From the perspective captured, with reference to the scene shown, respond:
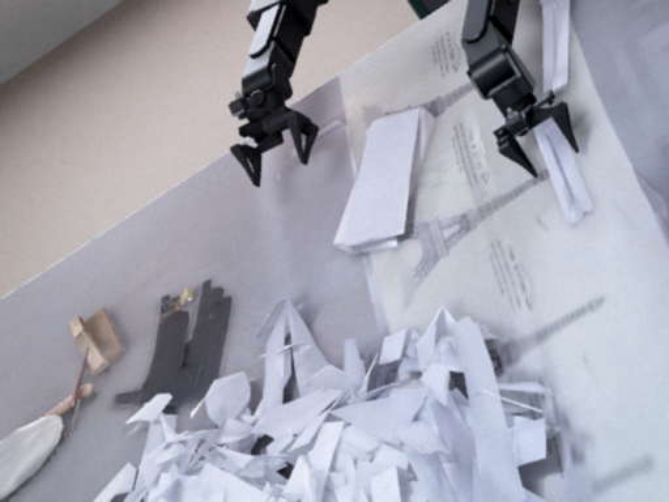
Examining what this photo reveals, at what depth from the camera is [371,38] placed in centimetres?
428.6

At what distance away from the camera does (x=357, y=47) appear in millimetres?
4302

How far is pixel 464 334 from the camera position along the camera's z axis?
228.7 centimetres

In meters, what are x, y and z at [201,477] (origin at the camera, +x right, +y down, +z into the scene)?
(-0.204, 0.350, 2.405)

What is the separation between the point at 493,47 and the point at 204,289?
0.761 meters

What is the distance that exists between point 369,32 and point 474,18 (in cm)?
190.9

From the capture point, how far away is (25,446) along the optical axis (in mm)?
2807

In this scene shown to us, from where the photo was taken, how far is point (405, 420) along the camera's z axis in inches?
86.22

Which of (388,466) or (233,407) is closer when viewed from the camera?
(388,466)

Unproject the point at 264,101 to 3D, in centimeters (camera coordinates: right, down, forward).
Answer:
(-12.0, -25.6, 266.7)

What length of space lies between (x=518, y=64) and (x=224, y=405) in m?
0.710

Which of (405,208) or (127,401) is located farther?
(127,401)

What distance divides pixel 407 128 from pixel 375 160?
0.076 metres

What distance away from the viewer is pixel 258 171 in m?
2.689

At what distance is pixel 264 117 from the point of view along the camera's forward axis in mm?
2653

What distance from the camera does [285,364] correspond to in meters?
2.546

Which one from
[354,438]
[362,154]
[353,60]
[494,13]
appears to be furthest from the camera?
[353,60]

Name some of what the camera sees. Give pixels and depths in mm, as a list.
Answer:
- white paper scrap (299,408): 2448 mm
- dark grey cutout (204,341): 2742 mm
- folded white paper (371,207): 2599 mm
